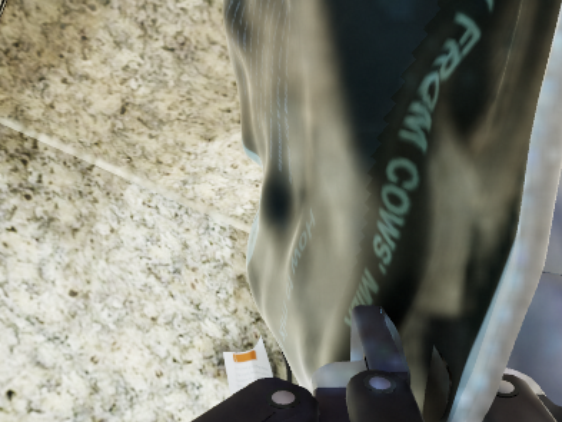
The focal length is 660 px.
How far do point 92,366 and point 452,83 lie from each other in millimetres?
448

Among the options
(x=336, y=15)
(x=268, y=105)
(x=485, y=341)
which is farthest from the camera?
(x=268, y=105)

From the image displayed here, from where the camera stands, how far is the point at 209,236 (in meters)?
0.654

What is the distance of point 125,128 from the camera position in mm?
579

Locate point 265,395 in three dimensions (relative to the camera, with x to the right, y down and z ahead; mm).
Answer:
(-3, 33, 117)

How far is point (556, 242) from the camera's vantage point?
463 mm

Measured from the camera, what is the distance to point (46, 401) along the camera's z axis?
0.470 m

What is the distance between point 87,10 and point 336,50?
381 mm

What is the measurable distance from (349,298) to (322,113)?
0.051 m

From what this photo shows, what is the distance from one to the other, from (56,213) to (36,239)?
3.4 cm

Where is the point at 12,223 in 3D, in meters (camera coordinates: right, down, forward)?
(-0.222, 0.011, 0.530)

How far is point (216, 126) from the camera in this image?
57.6 cm

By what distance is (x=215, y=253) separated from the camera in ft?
2.121

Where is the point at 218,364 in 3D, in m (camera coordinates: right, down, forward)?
(-0.056, 0.136, 0.578)

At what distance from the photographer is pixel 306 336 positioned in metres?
0.228

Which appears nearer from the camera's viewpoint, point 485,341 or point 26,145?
point 485,341

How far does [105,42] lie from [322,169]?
366 millimetres

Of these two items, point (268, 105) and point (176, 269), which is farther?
point (176, 269)

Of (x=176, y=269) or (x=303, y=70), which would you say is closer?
(x=303, y=70)

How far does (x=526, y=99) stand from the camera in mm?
92

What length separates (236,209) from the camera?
2.171ft

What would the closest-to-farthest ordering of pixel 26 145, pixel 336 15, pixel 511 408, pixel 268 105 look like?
1. pixel 511 408
2. pixel 336 15
3. pixel 268 105
4. pixel 26 145

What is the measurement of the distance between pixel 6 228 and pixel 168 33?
0.672ft
